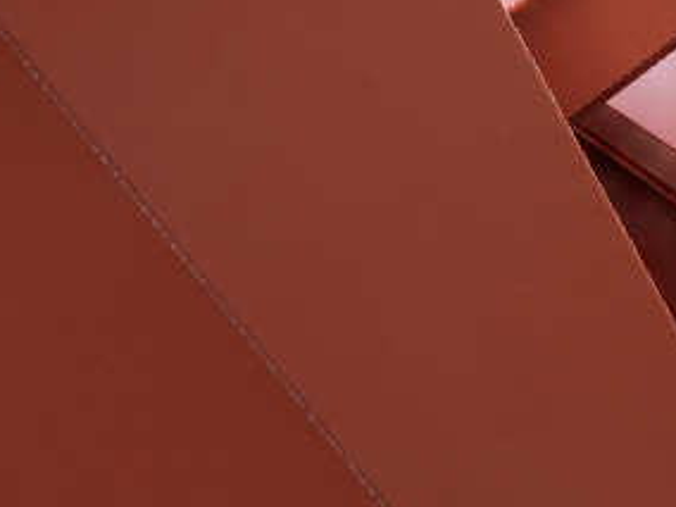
Can you tell me whether point <531, 98> or point <612, 482> is closer to the camera?
point <531, 98>

So how far away from us is point <360, 72> in this picture in inches? Roughly is fine.
approx. 10 inches

Please tell me the depth of point <15, 172> as seen from the camera. (in inches) Roughly is fine.
approx. 9 inches

Distance, point <360, 72> to point <15, 172> in inches? Roughly is fine.
approx. 2 inches

What is the depth value of point <484, 91> in inches? Roughly is fine.
approx. 10 inches

What's the camera's distance to point <72, 84> in inches? Roughly is fine.
approx. 9 inches

How far from the camera would you say point <148, 177> is in inches? Roughly is fine.
approx. 9 inches

